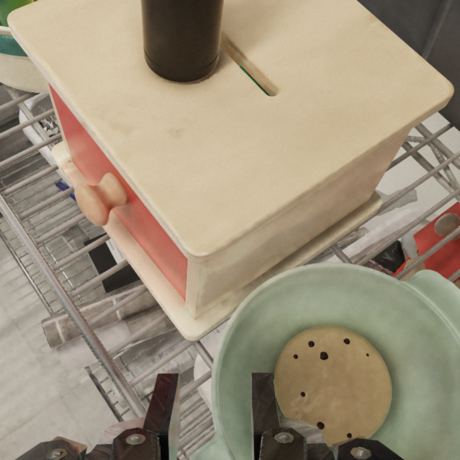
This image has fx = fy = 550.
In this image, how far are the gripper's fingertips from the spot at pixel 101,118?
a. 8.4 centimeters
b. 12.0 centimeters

b.

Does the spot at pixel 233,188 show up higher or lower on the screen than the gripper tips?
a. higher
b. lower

a.

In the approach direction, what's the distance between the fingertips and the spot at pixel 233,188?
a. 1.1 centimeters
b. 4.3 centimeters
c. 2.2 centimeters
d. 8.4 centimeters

b.

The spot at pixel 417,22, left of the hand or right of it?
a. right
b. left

a.

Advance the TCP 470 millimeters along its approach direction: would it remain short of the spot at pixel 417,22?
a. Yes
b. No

b.

